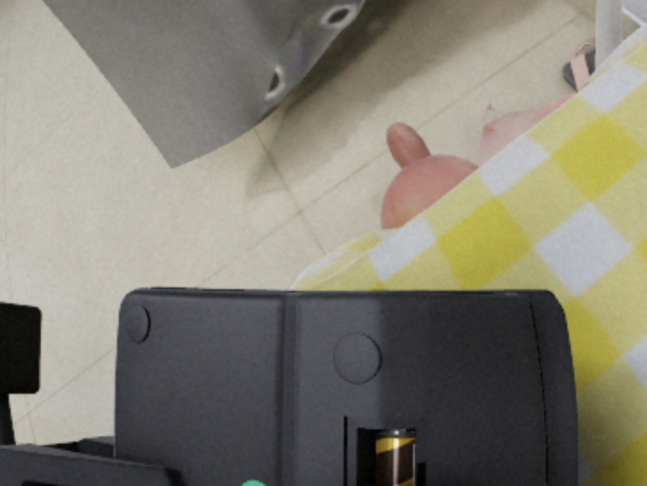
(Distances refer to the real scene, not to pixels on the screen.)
Q1. distance from the spot at (x=568, y=483) to the spot at (x=298, y=75)? Use a full sentence.
A1. The distance separating the spot at (x=568, y=483) and the spot at (x=298, y=75) is roughly 0.894 m.

Q2. how far away is the spot at (x=566, y=401) from the spot at (x=158, y=462)
Use a full sentence.
A2. Between the spot at (x=158, y=462) and the spot at (x=566, y=401), the distance is 0.122 m.

Q3. What's the distance to the spot at (x=566, y=401) from the camera position? Use a full sentence.
A3. Seen from the camera, the spot at (x=566, y=401) lies at a depth of 0.135 m.

Q4. From the camera's point of view, how much farther is the spot at (x=158, y=462) than the spot at (x=527, y=334)? Use a full sentence.
A4. The additional distance from the camera to the spot at (x=158, y=462), beyond the spot at (x=527, y=334), is 0.027 m.

